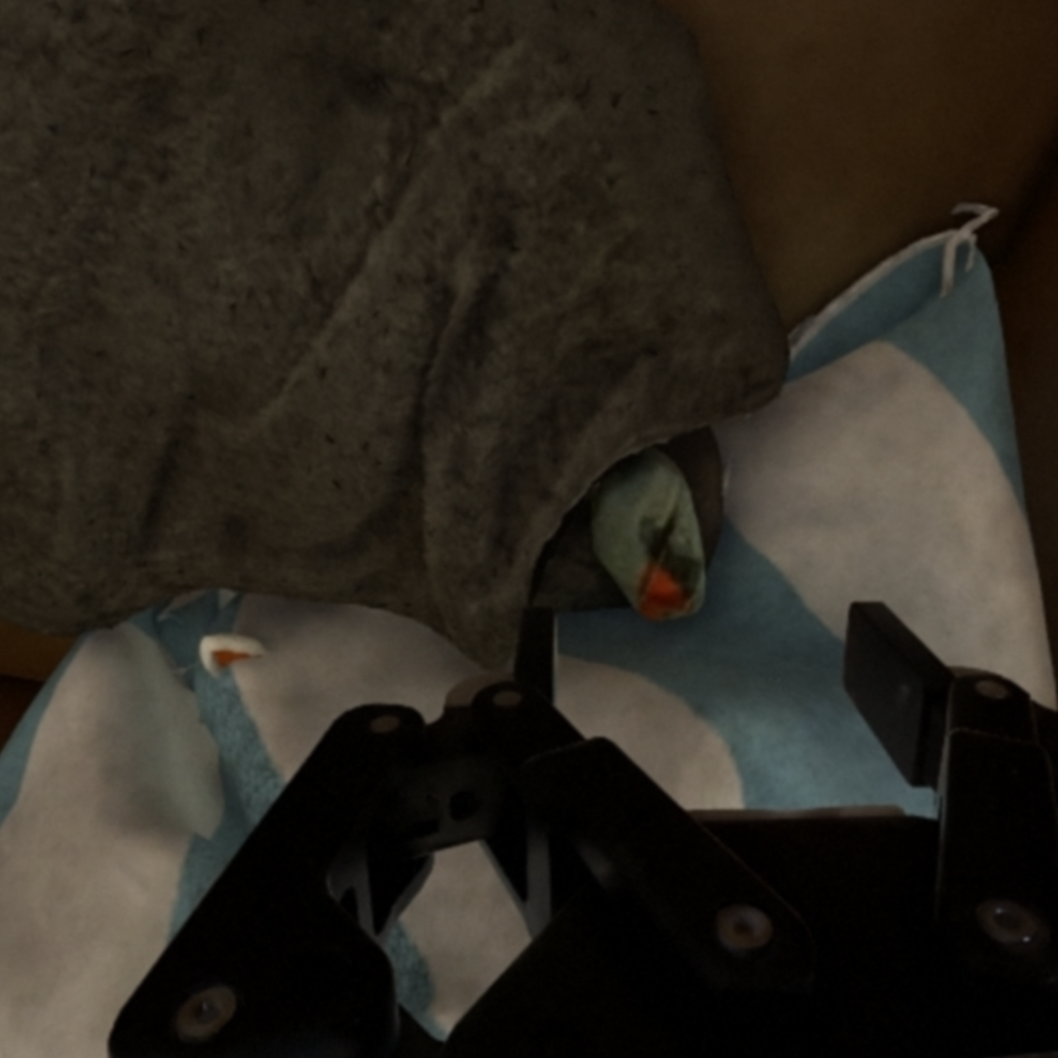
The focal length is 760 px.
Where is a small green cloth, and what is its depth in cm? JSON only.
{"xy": [645, 545], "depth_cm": 26.0}
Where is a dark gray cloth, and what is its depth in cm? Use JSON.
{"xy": [326, 318], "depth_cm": 21.2}
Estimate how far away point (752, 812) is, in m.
0.10
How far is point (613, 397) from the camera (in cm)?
23.9
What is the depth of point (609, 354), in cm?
24.3
